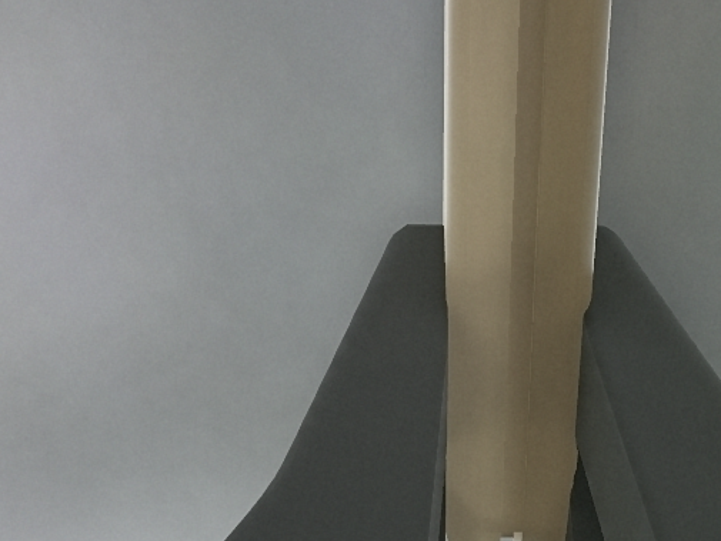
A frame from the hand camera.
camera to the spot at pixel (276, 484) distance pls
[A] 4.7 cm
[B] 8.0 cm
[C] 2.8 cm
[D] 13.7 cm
[B] 8.0 cm
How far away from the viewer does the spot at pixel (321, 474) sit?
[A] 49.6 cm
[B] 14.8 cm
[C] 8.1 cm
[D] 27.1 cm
[C] 8.1 cm
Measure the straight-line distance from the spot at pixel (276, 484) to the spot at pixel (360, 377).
1.1 cm.
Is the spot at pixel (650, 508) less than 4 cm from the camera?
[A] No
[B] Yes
[A] No
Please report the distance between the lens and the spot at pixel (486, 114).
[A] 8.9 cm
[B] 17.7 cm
[A] 8.9 cm
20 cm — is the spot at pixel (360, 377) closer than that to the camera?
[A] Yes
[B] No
[A] Yes
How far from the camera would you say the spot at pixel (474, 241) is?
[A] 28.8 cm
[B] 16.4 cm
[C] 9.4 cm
[C] 9.4 cm
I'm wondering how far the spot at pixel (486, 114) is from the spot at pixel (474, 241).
0.8 cm.
